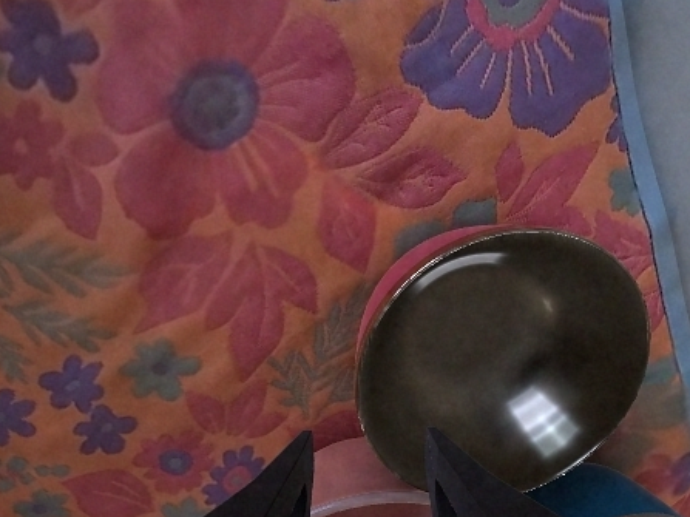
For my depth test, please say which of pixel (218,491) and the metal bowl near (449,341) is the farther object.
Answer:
It's pixel (218,491).
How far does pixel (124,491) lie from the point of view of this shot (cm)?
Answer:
The depth is 20.8 cm.
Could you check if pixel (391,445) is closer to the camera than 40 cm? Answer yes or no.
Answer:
yes
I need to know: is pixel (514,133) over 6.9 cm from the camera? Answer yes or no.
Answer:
yes
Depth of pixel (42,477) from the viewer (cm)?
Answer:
It's roughly 20.2 cm from the lens.
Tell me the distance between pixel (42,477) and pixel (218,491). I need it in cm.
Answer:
roughly 9.2 cm
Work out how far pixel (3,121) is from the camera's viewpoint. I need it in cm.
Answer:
16.5 cm or so.
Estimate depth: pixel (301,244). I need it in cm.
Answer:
17.9 cm, roughly.
